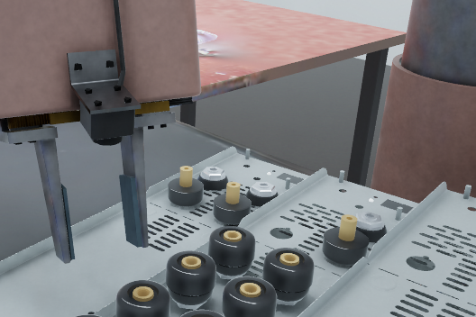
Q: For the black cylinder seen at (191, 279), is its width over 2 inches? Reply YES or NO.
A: NO
